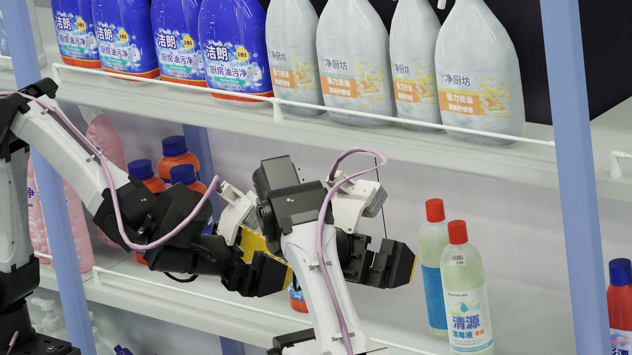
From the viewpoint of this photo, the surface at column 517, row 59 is 8.2 ft away.
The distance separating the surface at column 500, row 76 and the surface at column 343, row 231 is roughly 0.9 ft.
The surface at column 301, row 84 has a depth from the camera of 8.9 ft.
